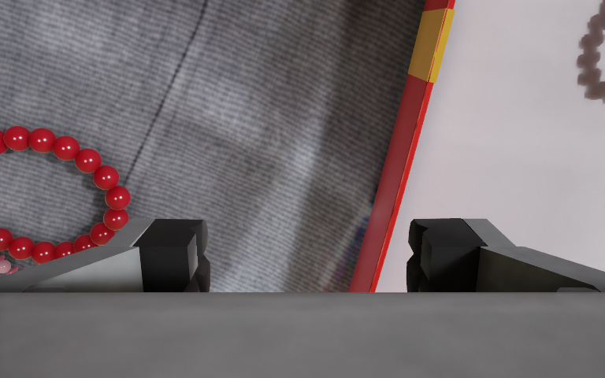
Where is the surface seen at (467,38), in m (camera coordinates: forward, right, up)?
(0.176, 0.060, 0.054)

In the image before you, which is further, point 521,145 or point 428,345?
point 521,145

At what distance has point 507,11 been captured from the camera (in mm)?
173

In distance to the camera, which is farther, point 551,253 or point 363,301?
point 551,253

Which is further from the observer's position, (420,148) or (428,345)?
(420,148)

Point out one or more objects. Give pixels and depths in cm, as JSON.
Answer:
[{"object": "red bead bracelet", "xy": [85, 157], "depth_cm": 18.3}]

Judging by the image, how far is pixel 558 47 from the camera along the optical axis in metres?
0.177

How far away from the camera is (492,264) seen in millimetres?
80

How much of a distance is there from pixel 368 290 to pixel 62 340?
0.145 meters

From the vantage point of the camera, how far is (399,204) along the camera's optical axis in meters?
0.165

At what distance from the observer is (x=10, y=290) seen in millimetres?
64

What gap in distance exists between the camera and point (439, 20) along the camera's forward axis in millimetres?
150

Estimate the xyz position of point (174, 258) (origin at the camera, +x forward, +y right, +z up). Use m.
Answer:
(0.083, -0.022, -0.012)

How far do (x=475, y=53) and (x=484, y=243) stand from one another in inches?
4.53

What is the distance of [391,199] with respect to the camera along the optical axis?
0.170 metres

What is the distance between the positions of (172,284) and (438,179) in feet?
0.438

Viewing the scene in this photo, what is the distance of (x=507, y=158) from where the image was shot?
189 millimetres
